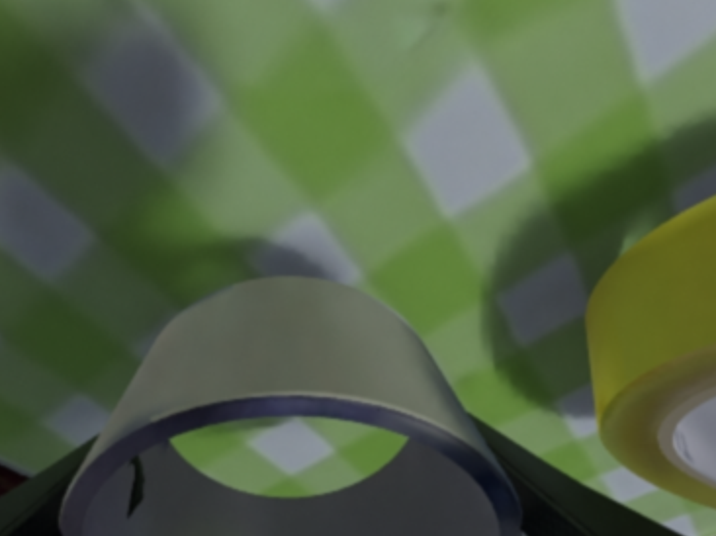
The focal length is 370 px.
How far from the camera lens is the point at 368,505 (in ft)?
0.35

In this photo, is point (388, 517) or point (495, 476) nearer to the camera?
point (495, 476)

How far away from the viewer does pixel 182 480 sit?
0.09m

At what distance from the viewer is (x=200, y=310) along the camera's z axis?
2.97 inches

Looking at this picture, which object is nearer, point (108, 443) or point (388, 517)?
point (108, 443)

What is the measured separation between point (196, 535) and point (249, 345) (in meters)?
0.07

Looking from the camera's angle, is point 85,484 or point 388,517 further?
point 388,517

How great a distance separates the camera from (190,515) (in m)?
0.09

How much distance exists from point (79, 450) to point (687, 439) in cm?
17.4

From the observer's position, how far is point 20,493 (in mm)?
47

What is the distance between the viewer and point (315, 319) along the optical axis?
0.07m

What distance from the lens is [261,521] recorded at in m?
0.10

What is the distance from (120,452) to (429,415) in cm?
4.6

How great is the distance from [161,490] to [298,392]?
7.3 centimetres

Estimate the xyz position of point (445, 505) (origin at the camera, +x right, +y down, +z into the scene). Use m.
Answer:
(0.018, 0.057, 0.088)

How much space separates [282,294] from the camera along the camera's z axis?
0.08 m

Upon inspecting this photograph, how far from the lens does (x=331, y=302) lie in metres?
0.08

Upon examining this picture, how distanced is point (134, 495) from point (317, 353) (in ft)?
0.21

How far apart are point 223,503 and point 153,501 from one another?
0.089 feet

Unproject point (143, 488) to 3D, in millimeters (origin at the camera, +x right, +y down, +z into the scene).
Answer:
(-56, 56, 77)

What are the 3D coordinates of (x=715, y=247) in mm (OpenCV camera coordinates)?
(78, -3, 109)
